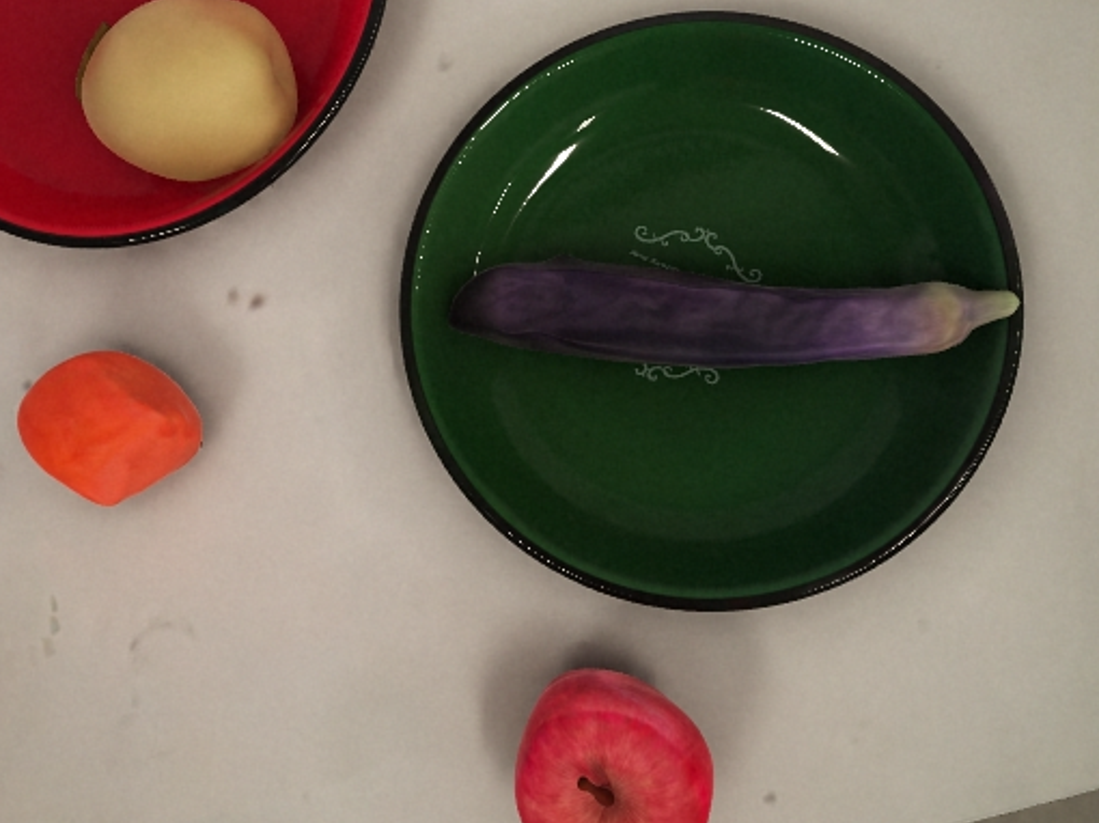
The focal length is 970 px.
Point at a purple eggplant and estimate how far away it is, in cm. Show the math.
Pixel: (807, 324)
Edges: (454, 298), (967, 336)
Size in the image = √((967 - 454)² + (336 - 298)²) = 514 px
Physical size ≈ 18.3 cm
Depth = focal length · physical size / size in the image = 970 · 18.3 / 514 = 34.5 cm
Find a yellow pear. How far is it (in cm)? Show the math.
Pixel: (171, 78)
Edges: (92, 130), (286, 46)
Size in the image = √((286 - 92)² + (130 - 46)²) = 211 px
Physical size ≈ 8.8 cm
Depth = focal length · physical size / size in the image = 970 · 8.8 / 211 = 40.5 cm
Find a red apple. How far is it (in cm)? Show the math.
Pixel: (572, 789)
Edges: (515, 766), (712, 766)
Size in the image = 712 - 515 = 197 px
Physical size ≈ 6.6 cm
Depth = focal length · physical size / size in the image = 970 · 6.6 / 197 = 32.5 cm
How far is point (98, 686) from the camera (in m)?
0.417
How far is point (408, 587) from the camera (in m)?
0.397
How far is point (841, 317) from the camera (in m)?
0.342
